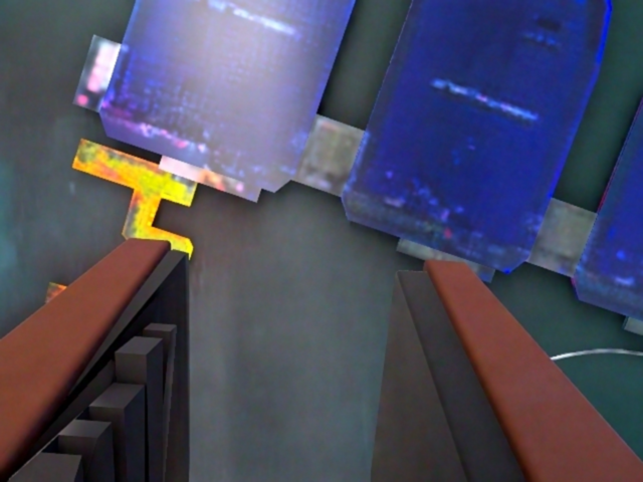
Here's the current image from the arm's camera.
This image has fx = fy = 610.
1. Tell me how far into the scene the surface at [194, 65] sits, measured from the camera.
Measured from the camera, the surface at [194, 65] is 10.0 centimetres away.
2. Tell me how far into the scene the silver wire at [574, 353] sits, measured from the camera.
Measured from the camera, the silver wire at [574, 353] is 10.9 centimetres away.
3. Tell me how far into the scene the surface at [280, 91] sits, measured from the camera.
Measured from the camera, the surface at [280, 91] is 10.1 centimetres away.
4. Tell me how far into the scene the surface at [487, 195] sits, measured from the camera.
Measured from the camera, the surface at [487, 195] is 10.3 centimetres away.
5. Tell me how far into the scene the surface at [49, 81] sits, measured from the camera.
Measured from the camera, the surface at [49, 81] is 10.3 centimetres away.
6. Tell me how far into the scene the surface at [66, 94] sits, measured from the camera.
Measured from the camera, the surface at [66, 94] is 10.4 centimetres away.
